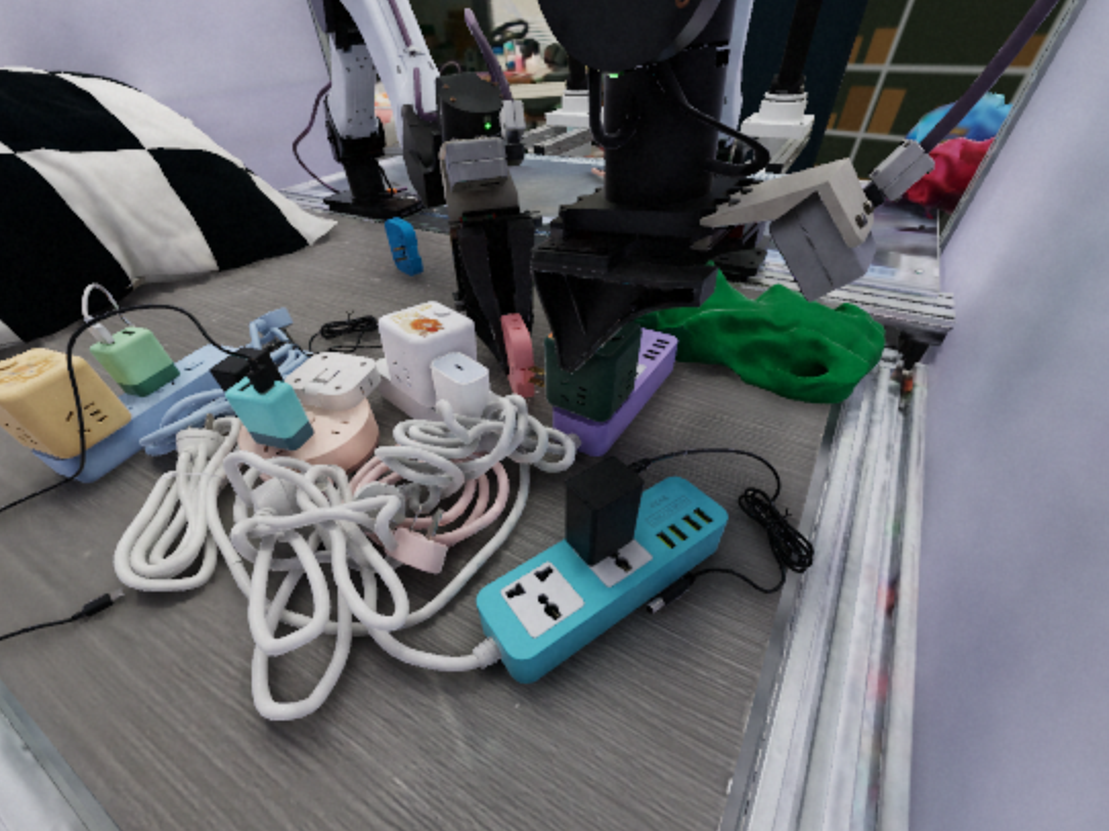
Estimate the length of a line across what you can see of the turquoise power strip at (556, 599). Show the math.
Physical size ≈ 17.1 cm
Edge pixels: (476, 657), (705, 494)
Apparent size = √((705 - 476)² + (657 - 494)²) = 281 px
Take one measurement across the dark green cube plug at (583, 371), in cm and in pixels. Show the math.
Physical size ≈ 7.1 cm
Edge pixels: (544, 371), (636, 371)
Apparent size = 636 - 544 = 92 px
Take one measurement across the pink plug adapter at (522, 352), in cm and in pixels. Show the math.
Physical size ≈ 7.2 cm
Edge pixels: (518, 313), (528, 396)
Apparent size = √((528 - 518)² + (396 - 313)²) = 84 px
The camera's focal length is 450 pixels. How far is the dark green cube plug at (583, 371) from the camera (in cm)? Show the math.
Depth = focal length · physical size / apparent size = 450 · 7.1 / 92 = 34.7 cm
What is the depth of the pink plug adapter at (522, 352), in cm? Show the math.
Depth = focal length · physical size / apparent size = 450 · 7.2 / 84 = 38.6 cm
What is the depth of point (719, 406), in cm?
40.2
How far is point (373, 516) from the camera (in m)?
0.264
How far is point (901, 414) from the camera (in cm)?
47.7
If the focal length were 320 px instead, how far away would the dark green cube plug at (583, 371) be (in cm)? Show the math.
Depth = focal length · physical size / apparent size = 320 · 7.1 / 92 = 24.7 cm
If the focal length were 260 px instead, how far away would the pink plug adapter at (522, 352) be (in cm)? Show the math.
Depth = focal length · physical size / apparent size = 260 · 7.2 / 84 = 22.3 cm
